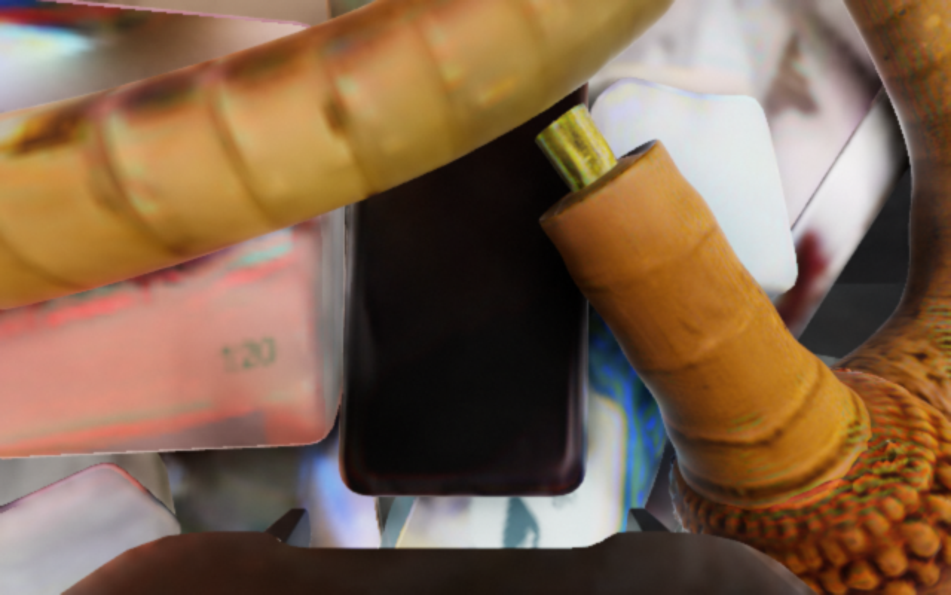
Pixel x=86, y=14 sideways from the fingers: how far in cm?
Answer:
Left 8.4 cm.
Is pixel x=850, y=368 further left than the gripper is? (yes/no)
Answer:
No.
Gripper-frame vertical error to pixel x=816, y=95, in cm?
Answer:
Up 11.5 cm.
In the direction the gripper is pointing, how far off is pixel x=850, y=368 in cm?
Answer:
3.7 cm.
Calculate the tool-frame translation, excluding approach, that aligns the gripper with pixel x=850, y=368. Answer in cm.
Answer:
Right 12.3 cm, up 2.8 cm.
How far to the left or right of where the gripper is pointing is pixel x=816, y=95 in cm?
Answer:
Right 13.3 cm.
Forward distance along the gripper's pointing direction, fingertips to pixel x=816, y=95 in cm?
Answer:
9.6 cm.
